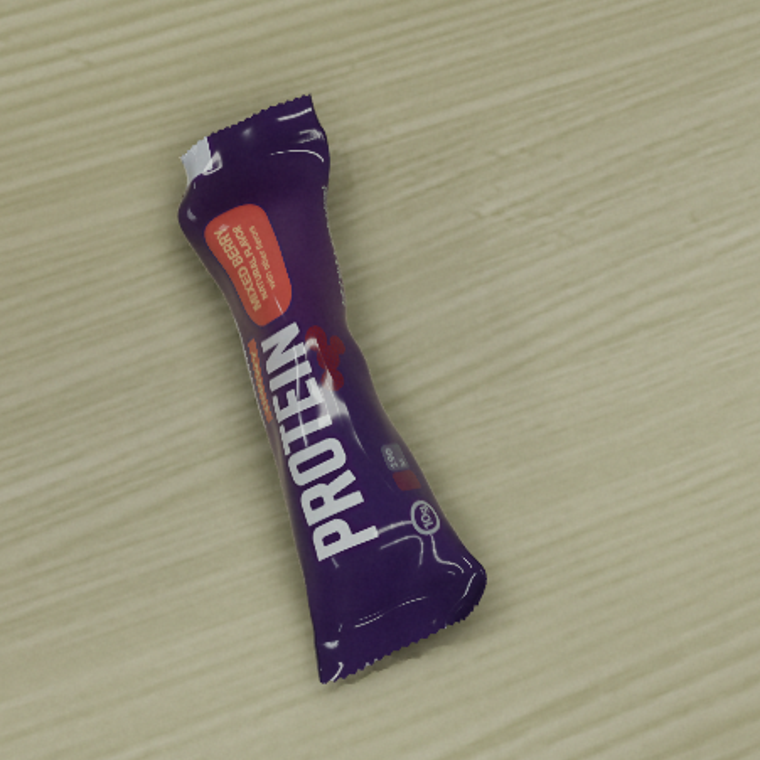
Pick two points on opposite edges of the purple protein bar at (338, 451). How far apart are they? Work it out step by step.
Physical size ≈ 14.4 cm
Edge pixels: (221, 130), (409, 645)
Apparent size = √((409 - 221)² + (645 - 130)²) = 548 px
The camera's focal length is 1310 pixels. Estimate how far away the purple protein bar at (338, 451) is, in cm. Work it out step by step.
Distance = focal length × physical size / apparent size = 1310 × 14.4 / 548 = 34.4 cm
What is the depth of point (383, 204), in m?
0.370
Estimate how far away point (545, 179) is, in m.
0.374
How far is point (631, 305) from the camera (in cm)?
36.1
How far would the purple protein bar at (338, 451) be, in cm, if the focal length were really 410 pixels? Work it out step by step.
Distance = focal length × physical size / apparent size = 410 × 14.4 / 548 = 10.8 cm
